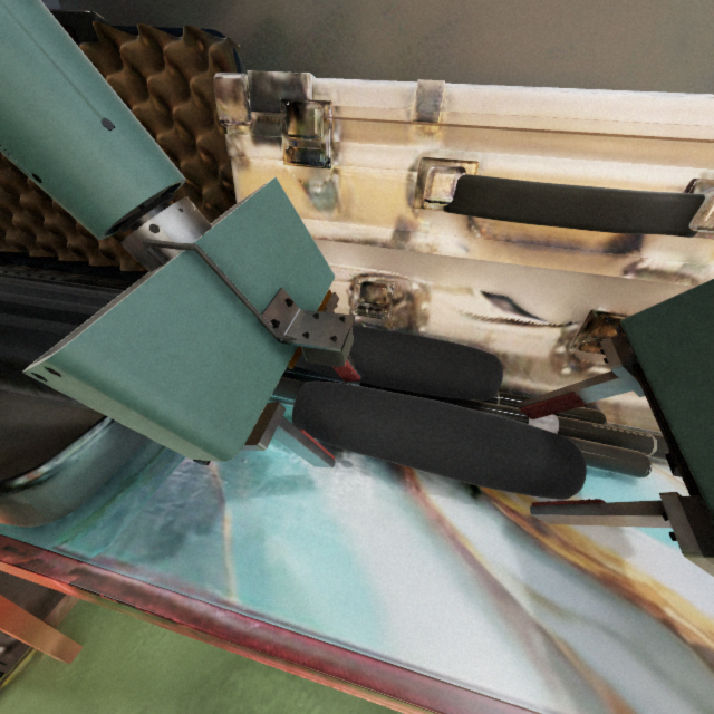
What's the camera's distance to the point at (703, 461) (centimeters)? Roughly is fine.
13 centimetres

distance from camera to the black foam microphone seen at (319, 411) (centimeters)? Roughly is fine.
22 centimetres

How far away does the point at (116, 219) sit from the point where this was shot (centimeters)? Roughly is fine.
11 centimetres

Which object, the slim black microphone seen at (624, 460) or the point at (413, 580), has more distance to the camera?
The slim black microphone seen at (624, 460)

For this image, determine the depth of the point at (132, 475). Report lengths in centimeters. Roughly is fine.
21 centimetres

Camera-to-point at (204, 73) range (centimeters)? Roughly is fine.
28 centimetres

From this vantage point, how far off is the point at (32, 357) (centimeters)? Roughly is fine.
24 centimetres

